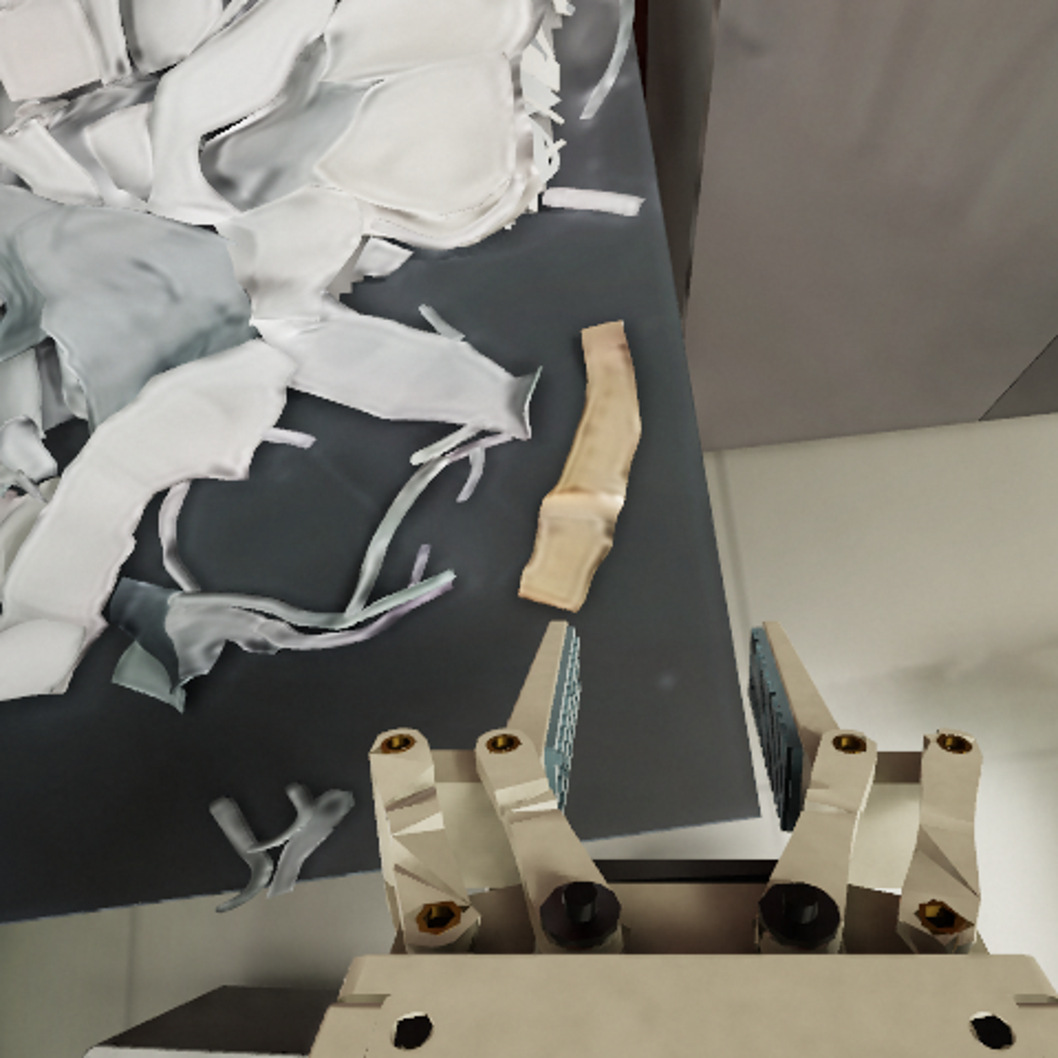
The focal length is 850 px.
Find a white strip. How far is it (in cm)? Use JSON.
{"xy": [98, 521], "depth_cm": 37.7}
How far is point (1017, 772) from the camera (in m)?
1.092
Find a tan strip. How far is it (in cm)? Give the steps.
Pixel: (602, 492)
Endpoints: (556, 606), (623, 333)
Size in pixels = √((623 - 556)² + (606 - 333)²) = 281 px
Actual size ≈ 13.1 cm
Depth = focal length · actual size / size in pixels = 850 · 13.1 / 281 = 39.6 cm
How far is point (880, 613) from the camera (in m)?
1.153
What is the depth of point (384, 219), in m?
0.418
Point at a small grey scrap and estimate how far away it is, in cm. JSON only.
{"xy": [225, 812], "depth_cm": 34.7}
